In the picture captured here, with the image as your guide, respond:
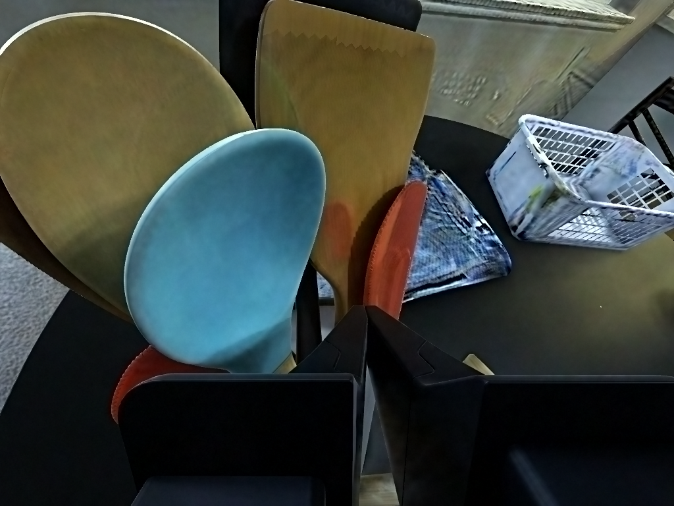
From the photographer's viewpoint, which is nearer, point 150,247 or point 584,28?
point 150,247

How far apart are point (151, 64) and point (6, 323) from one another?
1.29 metres

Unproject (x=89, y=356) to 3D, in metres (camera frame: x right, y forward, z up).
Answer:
(-0.223, 0.258, -0.093)

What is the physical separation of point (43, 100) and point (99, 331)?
288 millimetres

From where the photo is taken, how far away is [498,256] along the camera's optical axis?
42.7 cm

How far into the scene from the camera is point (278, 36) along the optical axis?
2.99 inches

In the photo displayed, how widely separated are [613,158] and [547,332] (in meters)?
0.42

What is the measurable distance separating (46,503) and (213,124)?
1.004ft

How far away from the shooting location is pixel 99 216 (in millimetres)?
75

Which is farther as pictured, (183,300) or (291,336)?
(291,336)

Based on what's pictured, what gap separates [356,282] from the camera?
14.0 cm

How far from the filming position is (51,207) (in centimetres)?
6.7

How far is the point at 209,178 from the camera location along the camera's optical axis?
5.3cm

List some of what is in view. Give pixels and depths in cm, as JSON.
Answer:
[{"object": "red orange utensil", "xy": [393, 253], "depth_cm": 13.6}, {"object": "white plastic basket", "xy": [555, 219], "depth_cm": 42.3}, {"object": "teal utensil", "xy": [237, 206], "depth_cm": 7.3}]

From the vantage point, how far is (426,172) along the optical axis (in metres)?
0.49

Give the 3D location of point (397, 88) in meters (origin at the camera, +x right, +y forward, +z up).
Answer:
(0.025, 0.115, 0.066)

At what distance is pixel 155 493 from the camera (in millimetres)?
35

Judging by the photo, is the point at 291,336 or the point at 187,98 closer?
the point at 187,98
